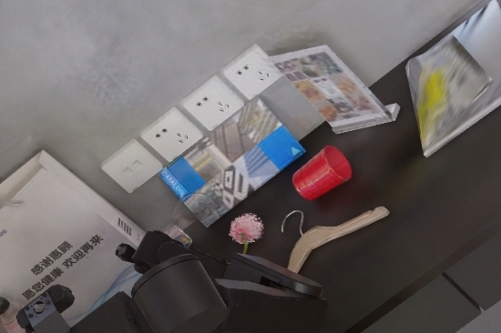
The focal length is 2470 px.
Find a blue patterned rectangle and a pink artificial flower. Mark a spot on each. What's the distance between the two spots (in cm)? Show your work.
Blue patterned rectangle: at (214, 162), depth ≈ 474.2 cm
Pink artificial flower: at (249, 222), depth ≈ 463.2 cm
Offset in the image plane ≈ 13.2 cm
Depth offset = 474.2 - 463.2 = 11.0 cm
Straight-line distance = sqrt(offset in the image plane^2 + depth offset^2) = sqrt(13.2^2 + 11.0^2) = 17.2 cm
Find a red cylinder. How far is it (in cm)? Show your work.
Pixel: (333, 173)
Edges: (297, 190), (346, 157)
Apparent span = sqrt((346 - 297)^2 + (190 - 157)^2) = 59 px
True span ≈ 11.2 cm
Depth = focal length * true span / apparent span = 2470 * 11.2 / 59 = 468.9 cm
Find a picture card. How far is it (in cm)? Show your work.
Pixel: (300, 67)
Edges: (286, 52), (374, 125)
Apparent span = sqrt((374 - 286)^2 + (125 - 52)^2) = 114 px
True span ≈ 22.4 cm
Depth = focal length * true span / apparent span = 2470 * 22.4 / 114 = 485.3 cm
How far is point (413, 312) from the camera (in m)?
4.32
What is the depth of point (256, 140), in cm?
472.5
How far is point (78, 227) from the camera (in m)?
4.67
